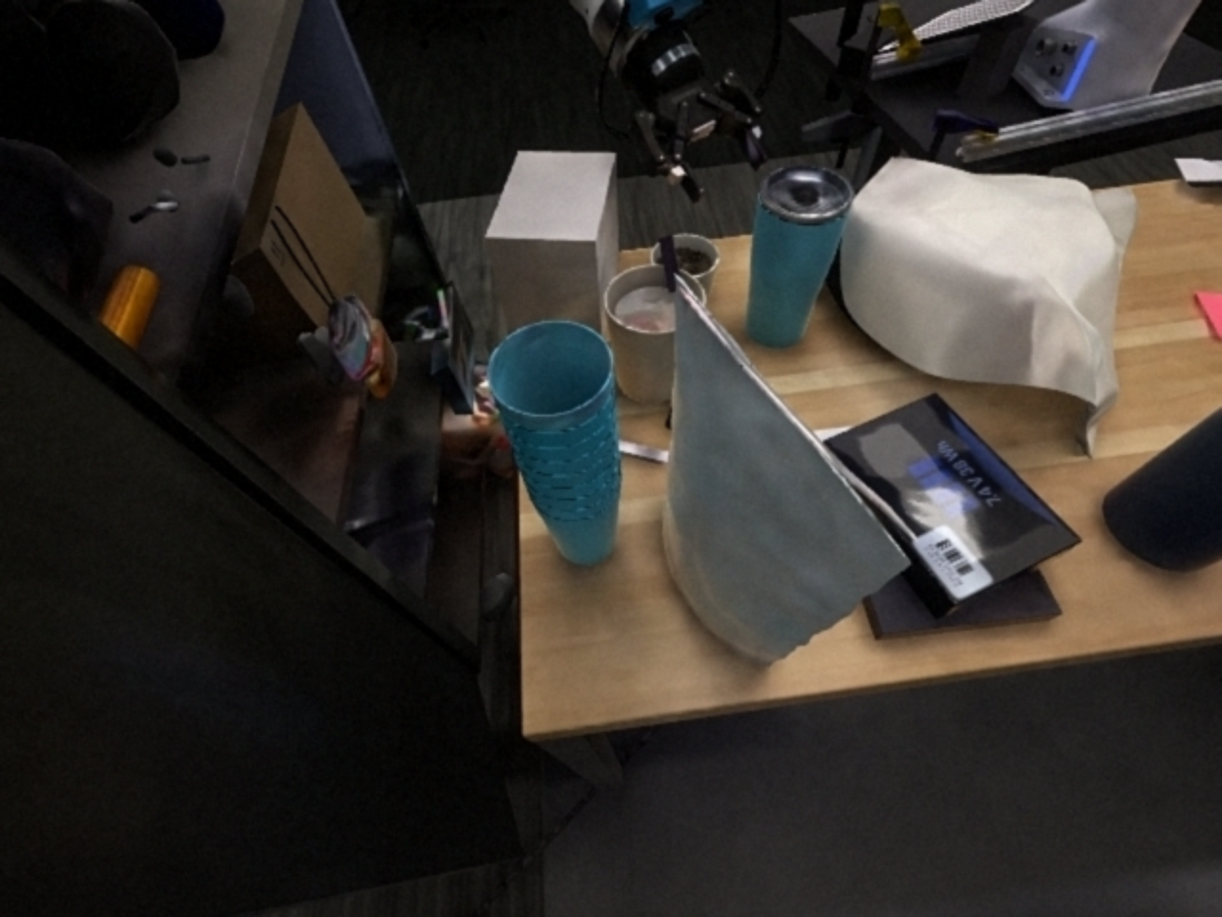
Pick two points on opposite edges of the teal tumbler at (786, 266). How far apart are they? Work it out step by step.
Physical size ≈ 7.9 cm
Edge pixels: (750, 261), (828, 272)
Size in pixels = √((828 − 750)² + (272 − 261)²) = 79 px
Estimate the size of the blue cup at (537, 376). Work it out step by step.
Physical size ≈ 8.0 cm
Edge pixels: (487, 376), (612, 376)
Size in pixels = 612 − 487 = 125 px
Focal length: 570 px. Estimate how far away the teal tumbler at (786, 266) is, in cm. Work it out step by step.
Distance = focal length × physical size / size in pixels = 570 × 7.9 / 79 = 57.0 cm
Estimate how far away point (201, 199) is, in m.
0.683
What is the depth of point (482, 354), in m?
2.107
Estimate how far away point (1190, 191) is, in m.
0.782
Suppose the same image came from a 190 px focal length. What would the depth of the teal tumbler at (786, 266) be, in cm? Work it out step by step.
Distance = focal length × physical size / size in pixels = 190 × 7.9 / 79 = 19.0 cm
